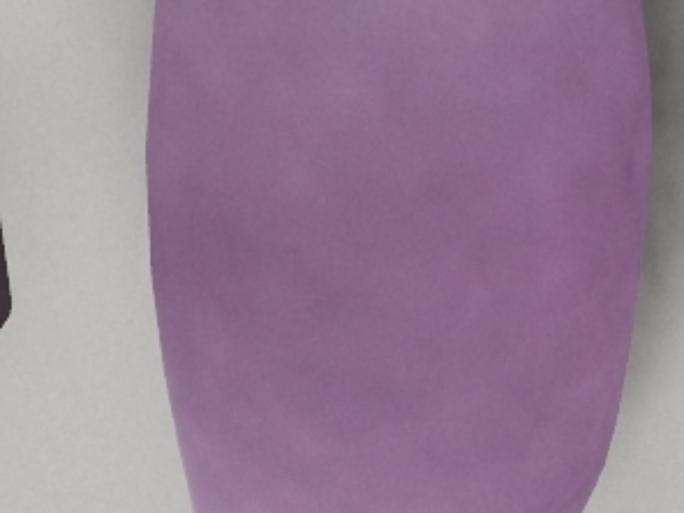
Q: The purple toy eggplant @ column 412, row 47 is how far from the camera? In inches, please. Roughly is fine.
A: 3 inches
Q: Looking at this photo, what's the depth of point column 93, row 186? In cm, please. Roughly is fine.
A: 12 centimeters
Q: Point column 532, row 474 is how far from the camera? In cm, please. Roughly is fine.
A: 9 centimeters
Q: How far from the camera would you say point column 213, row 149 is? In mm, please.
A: 78 millimeters
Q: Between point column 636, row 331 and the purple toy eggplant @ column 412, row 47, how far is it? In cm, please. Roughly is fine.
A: 6 centimeters
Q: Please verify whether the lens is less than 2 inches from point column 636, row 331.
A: no
